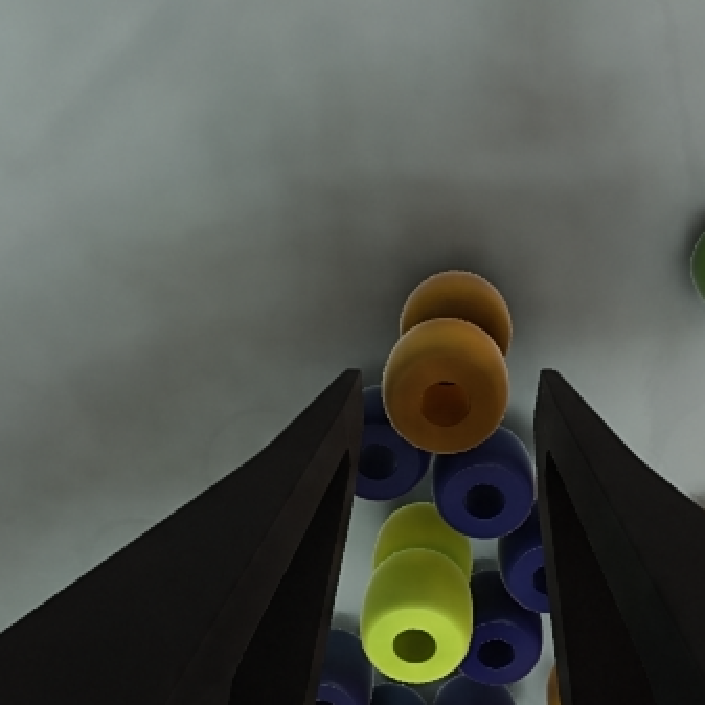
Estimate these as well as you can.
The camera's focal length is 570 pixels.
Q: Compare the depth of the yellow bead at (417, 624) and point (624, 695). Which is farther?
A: the yellow bead at (417, 624)
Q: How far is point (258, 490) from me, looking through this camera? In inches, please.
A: 2.9 inches
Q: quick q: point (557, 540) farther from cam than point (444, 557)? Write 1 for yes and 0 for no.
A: 0
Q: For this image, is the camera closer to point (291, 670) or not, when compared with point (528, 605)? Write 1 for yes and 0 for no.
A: 1
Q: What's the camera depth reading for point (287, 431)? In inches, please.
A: 3.5 inches
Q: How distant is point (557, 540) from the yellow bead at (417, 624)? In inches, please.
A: 2.6 inches
